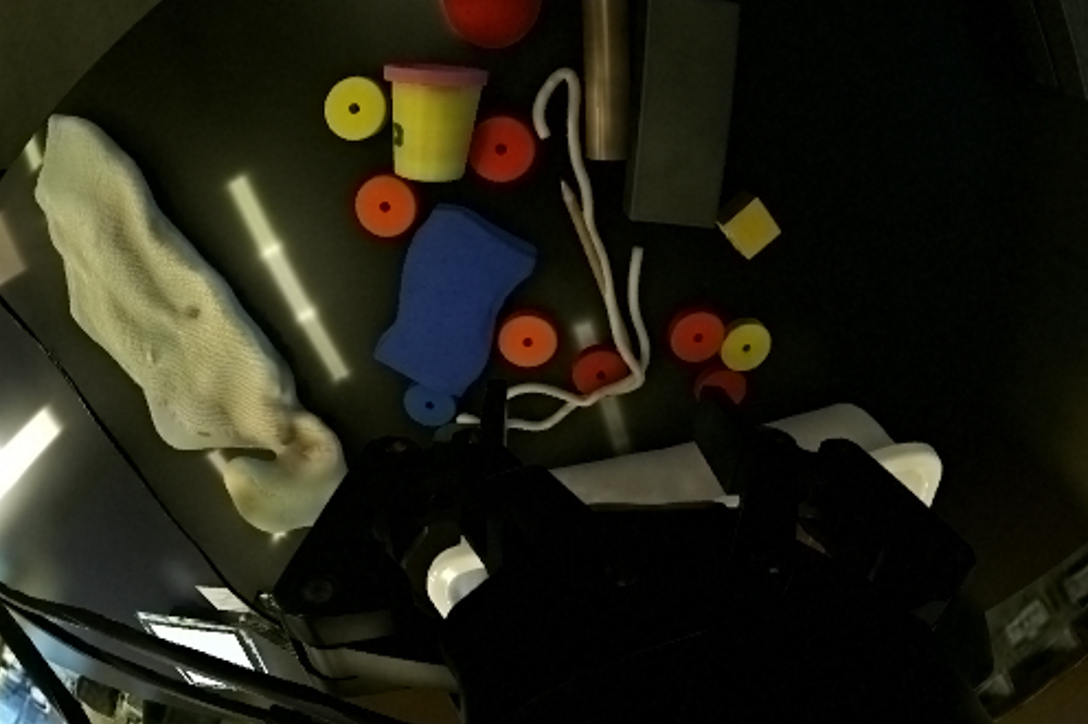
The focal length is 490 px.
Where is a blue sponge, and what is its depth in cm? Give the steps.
Pixel: (439, 352)
Endpoints: (402, 274), (495, 321)
Span in pixels = sqrt((495 - 402)^2 + (321 - 274)^2) = 104 px
Physical span ≈ 6.2 cm
Depth = focal length * physical span / span in pixels = 490 * 6.2 / 104 = 29.2 cm
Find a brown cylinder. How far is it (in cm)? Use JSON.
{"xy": [602, 77], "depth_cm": 21.6}
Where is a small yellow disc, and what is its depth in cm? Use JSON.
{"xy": [363, 128], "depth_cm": 24.2}
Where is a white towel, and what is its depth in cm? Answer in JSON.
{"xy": [137, 286], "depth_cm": 26.4}
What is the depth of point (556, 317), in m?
0.310
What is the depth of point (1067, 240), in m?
0.246
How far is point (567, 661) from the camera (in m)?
0.063
